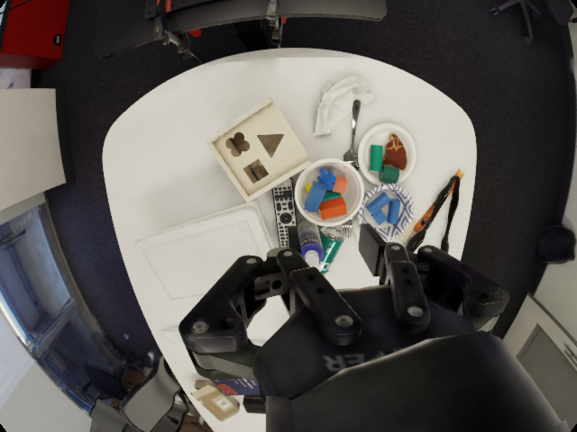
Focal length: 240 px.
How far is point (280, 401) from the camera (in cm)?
4.7
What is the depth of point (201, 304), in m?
0.085
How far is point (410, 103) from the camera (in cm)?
50.0
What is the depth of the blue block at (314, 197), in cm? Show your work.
Real span ~ 6.7 cm
Opposite edges: (309, 211), (320, 182)
Span in pixels = sqrt((320 - 309)**2 + (211 - 182)**2) = 31 px
Distance from the camera = focal length * real span / span in pixels = 240 * 6.7 / 31 = 51.9 cm
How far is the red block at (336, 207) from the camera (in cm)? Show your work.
Real span ~ 6.1 cm
Opposite edges: (319, 211), (346, 205)
Span in pixels = sqrt((346 - 319)**2 + (211 - 205)**2) = 28 px
Distance from the camera = focal length * real span / span in pixels = 240 * 6.1 / 28 = 52.3 cm
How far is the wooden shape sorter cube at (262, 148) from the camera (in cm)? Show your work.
Real span ~ 14.1 cm
Opposite edges: (226, 173), (292, 129)
Span in pixels = sqrt((292 - 226)**2 + (173 - 129)**2) = 79 px
Distance from the camera = focal length * real span / span in pixels = 240 * 14.1 / 79 = 42.8 cm
